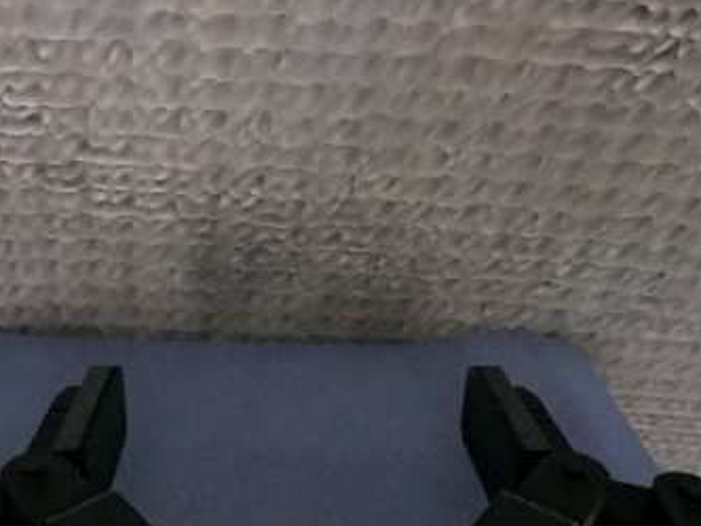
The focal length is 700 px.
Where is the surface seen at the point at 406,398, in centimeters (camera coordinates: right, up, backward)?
(1.5, -3.9, -20.1)

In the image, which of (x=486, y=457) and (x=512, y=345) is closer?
(x=486, y=457)

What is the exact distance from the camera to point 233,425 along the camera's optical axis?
186mm

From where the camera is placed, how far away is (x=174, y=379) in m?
0.20

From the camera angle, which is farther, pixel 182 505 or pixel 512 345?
pixel 512 345

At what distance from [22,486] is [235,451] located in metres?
0.07

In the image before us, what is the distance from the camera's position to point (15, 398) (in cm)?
18.5

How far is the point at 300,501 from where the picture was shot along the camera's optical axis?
0.17 m

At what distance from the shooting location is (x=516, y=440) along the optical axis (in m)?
0.14

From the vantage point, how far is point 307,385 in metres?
0.20

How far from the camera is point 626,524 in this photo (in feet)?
0.43

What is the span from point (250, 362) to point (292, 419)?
26 millimetres

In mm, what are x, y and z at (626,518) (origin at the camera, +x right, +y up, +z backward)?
(48, -46, -131)

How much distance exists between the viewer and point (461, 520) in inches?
6.59

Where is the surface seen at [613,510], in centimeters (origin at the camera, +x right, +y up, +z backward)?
(4.7, -4.6, -13.2)

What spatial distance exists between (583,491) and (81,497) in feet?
0.29

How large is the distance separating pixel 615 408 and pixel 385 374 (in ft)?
0.21

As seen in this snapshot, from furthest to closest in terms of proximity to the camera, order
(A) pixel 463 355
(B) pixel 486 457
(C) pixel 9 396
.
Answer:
(A) pixel 463 355, (C) pixel 9 396, (B) pixel 486 457

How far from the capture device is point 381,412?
195mm

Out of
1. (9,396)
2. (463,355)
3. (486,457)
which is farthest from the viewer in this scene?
(463,355)

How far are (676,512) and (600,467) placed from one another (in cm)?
1.4
